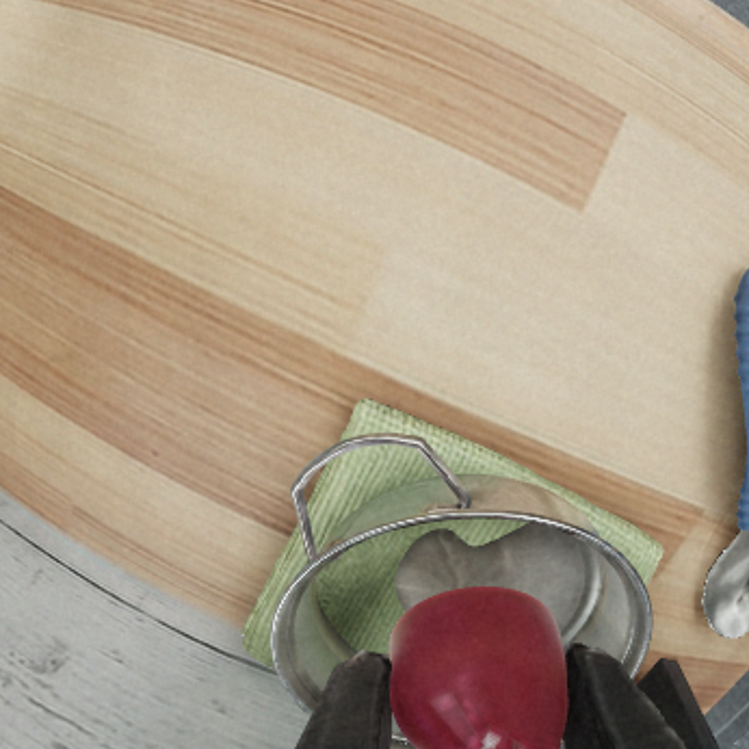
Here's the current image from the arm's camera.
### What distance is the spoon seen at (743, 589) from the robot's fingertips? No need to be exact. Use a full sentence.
Measured from the fingertips, the spoon is 12 cm away.

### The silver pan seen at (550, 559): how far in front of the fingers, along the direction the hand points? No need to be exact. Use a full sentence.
Measured along the approach axis, the fingertips are short of the silver pan seen at (550, 559) by 4 cm.

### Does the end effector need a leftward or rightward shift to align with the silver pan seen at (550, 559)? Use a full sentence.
Aligning the TCP with the silver pan seen at (550, 559) requires a shift to the right.

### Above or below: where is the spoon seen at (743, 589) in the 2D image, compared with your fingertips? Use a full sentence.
The spoon seen at (743, 589) appears above the fingertips in the 2D image.

